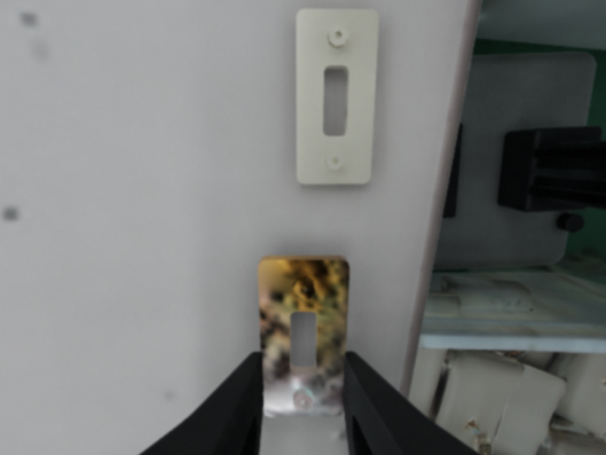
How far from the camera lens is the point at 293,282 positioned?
7.2 centimetres

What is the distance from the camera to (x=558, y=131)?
53.4cm

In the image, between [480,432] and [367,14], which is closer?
[367,14]

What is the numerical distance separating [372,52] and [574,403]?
0.842 metres

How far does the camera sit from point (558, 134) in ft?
1.756

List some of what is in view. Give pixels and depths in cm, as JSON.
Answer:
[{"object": "off-white clasp plate", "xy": [339, 157], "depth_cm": 8.5}]

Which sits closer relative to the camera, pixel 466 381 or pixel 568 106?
pixel 466 381

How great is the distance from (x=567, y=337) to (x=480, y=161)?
14.52 inches

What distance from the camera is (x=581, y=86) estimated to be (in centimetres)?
59.7

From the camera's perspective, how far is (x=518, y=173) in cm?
58.1

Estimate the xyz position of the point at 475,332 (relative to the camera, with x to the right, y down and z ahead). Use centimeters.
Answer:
(23.2, 14.1, 39.6)

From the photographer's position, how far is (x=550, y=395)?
1.833 ft

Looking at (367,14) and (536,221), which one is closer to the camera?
(367,14)

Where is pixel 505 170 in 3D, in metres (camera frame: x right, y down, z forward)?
(0.426, -0.121, 0.614)

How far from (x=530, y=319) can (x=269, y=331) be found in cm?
63.1

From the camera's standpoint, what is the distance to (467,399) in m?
0.542

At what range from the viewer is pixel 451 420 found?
54.6 centimetres

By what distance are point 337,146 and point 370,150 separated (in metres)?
0.010
